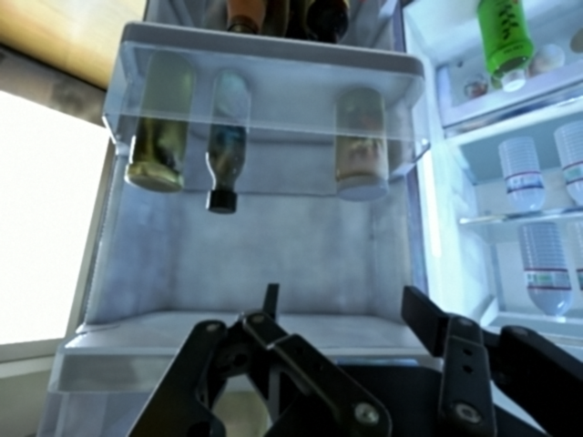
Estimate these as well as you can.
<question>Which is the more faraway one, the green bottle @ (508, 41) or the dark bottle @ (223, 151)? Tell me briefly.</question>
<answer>The green bottle is further.</answer>
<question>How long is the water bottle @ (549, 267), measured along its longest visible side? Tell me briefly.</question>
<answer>It's 193 mm long.</answer>
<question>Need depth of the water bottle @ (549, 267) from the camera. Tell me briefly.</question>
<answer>It's 485 mm away.</answer>
